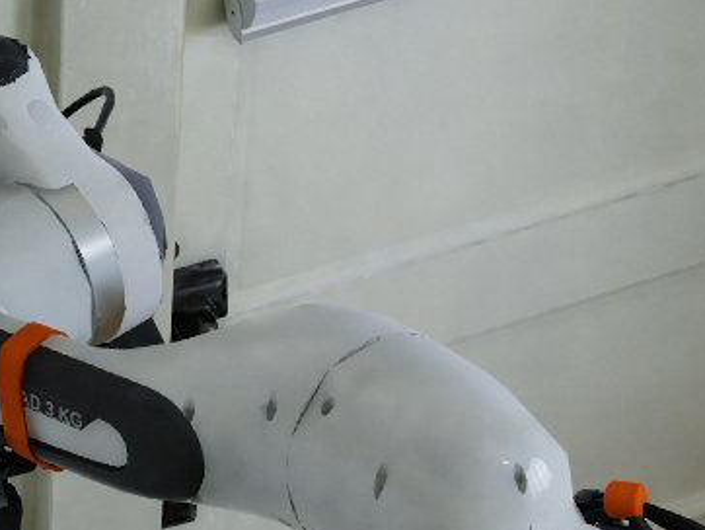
range to the surface at (351, 447): 1.94m.
the surface at (596, 125) depth estimate: 3.10m.
the surface at (285, 178) distance from lens: 2.98m.
the surface at (425, 217) ↔ the surface at (285, 178) distance: 0.14m.
sensor-to-surface at (24, 433) distance: 2.06m.
lens-to-surface at (213, 113) distance: 2.89m.
depth excess of the surface at (425, 217) over the surface at (127, 262): 0.92m.
distance between the surface at (596, 125) and the surface at (24, 433): 1.12m.
